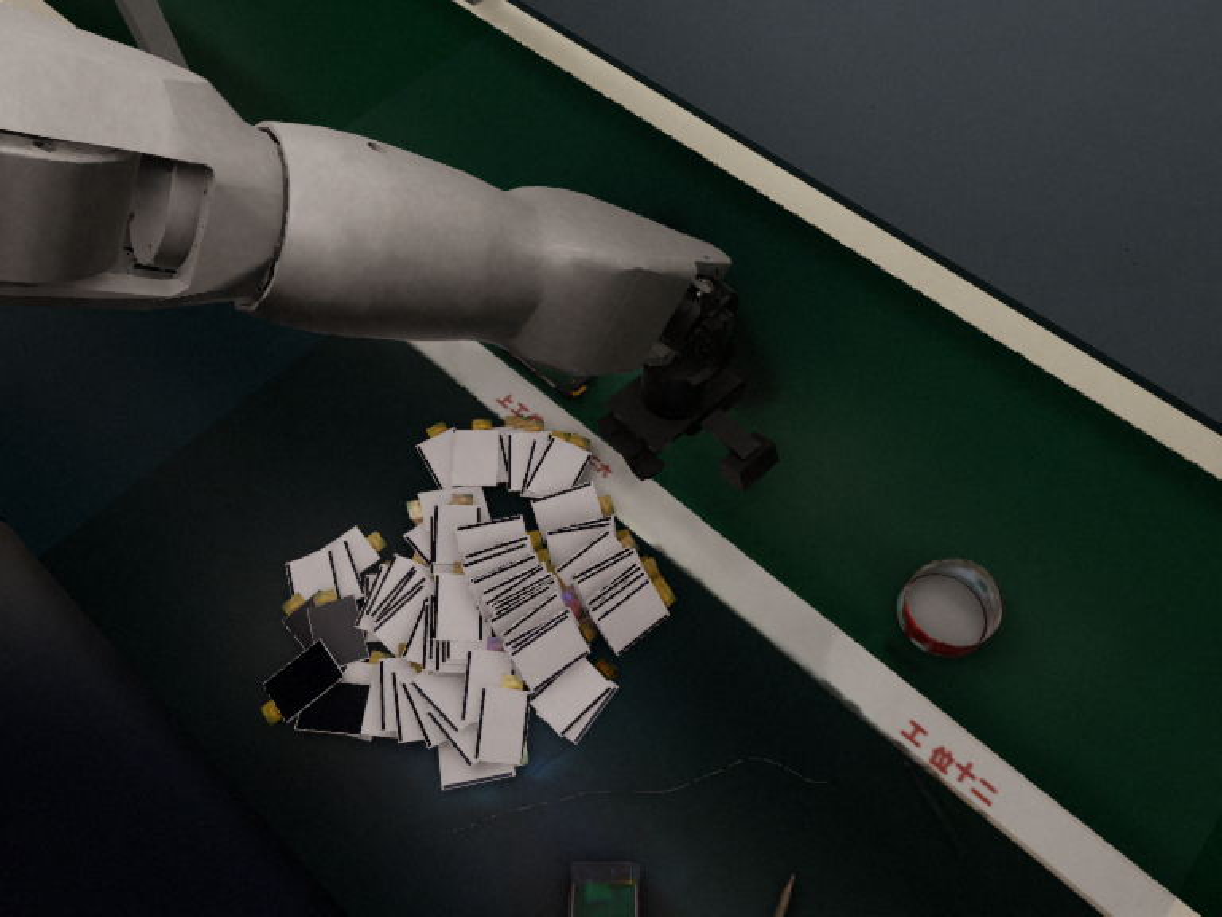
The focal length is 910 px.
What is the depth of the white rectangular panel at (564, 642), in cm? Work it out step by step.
Real size ≈ 7.7 cm
Edges: (520, 673), (591, 624)
Size in the image = √((591 - 520)² + (673 - 624)²) = 86 px
Distance from the camera = focal length × real size / size in the image = 910 × 7.7 / 86 = 81.5 cm
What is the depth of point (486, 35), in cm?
125.7
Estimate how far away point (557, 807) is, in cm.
77.7
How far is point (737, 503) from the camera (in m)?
0.915
